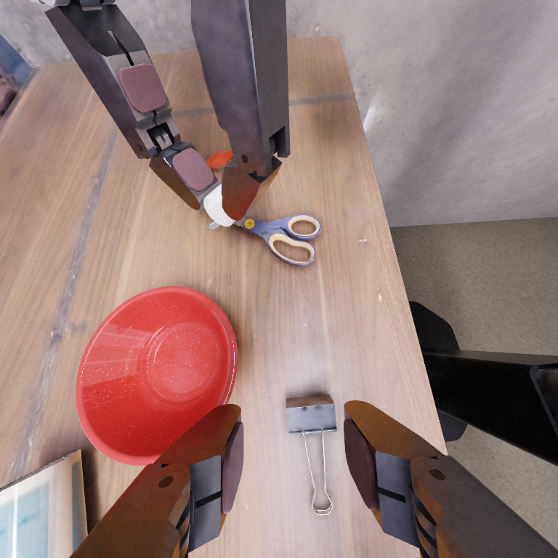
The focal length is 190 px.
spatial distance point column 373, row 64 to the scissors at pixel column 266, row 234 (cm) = 61
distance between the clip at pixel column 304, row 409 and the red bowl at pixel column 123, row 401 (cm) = 19
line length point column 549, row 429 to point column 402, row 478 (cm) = 42
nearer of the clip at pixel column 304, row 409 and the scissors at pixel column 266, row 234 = clip
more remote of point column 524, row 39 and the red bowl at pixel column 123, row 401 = point column 524, row 39
